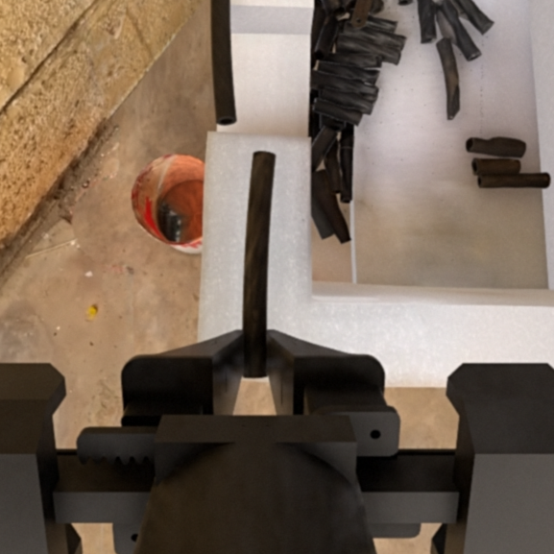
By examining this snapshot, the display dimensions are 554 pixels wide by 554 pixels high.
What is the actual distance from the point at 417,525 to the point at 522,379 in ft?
0.172

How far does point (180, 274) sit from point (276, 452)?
668 mm

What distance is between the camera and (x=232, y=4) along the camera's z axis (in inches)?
9.74

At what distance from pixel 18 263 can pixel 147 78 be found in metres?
0.381

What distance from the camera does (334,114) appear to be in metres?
0.351

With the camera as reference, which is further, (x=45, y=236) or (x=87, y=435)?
(x=45, y=236)

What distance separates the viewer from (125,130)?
0.762m

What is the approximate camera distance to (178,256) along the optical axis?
76.1 centimetres

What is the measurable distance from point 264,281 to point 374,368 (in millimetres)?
80

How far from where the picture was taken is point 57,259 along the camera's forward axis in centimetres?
77.0

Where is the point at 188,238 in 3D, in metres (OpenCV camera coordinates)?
(-0.148, -0.068, 0.756)

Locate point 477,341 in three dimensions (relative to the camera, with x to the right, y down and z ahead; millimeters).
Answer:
(99, 30, 241)

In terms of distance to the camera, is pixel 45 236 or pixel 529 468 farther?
pixel 45 236

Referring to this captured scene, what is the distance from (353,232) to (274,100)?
0.414 feet

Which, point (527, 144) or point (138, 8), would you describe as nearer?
point (527, 144)

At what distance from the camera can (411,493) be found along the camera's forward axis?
0.441 ft

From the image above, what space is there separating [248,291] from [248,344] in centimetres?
2.4

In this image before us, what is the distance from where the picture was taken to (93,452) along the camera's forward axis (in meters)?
0.135

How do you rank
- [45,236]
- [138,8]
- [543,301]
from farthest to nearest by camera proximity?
[45,236] → [138,8] → [543,301]

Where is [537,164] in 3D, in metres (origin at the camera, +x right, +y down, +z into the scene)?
(0.201, -0.089, 0.356)

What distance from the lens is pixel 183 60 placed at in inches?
30.10

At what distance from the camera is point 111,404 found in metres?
0.755

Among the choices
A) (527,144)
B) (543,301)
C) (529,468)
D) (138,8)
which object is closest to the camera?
(529,468)
